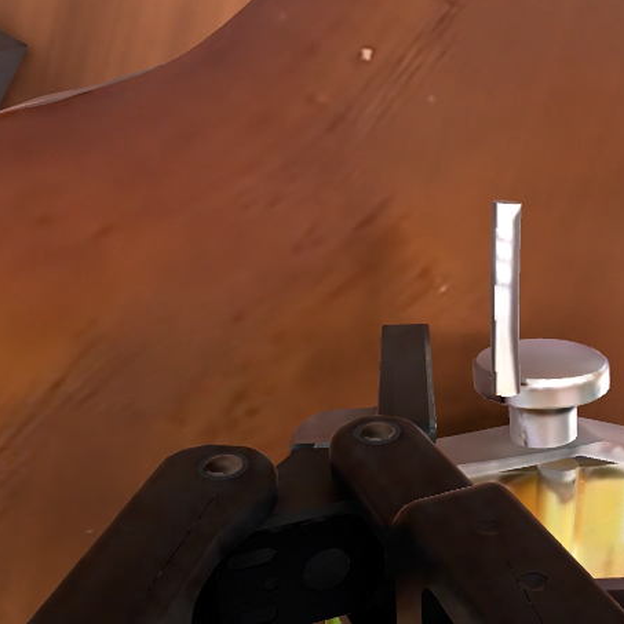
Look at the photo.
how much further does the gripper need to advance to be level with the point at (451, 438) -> about 0.095 m
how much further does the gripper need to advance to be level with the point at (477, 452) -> about 0.082 m
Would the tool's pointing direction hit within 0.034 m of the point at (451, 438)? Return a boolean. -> false
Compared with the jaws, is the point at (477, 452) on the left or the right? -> left
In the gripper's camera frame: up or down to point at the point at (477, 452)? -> down
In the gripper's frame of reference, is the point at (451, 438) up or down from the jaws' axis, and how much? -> down 0.067 m
